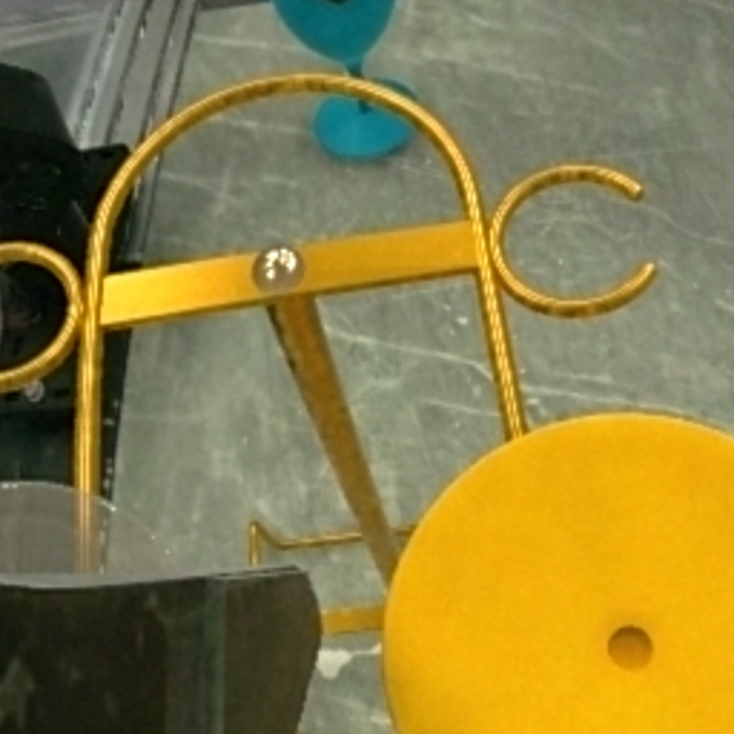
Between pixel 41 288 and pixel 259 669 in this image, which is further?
pixel 41 288

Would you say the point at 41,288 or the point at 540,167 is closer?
the point at 41,288

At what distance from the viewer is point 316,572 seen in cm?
49.4

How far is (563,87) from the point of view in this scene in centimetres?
62.6

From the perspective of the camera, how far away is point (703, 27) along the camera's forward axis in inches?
25.11

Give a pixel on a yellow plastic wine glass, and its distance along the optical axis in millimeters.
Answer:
[617,669], 133 millimeters

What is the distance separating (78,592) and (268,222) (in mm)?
546

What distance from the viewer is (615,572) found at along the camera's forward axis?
13.9 cm

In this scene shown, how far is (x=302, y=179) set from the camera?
2.035 ft

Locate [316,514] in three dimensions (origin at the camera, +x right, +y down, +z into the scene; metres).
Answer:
(-0.029, 0.081, 0.509)

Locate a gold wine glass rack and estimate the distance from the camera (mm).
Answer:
(296, 319), 183 mm

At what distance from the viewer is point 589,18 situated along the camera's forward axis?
0.657m

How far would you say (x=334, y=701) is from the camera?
46.0 cm

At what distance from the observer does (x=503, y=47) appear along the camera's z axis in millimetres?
653

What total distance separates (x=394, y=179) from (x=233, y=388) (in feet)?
0.577

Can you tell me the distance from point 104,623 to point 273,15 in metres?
0.698

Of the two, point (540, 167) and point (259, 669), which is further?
point (540, 167)

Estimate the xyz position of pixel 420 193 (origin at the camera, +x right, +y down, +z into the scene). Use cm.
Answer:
(3.3, -11.3, 59.9)

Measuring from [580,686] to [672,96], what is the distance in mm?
564
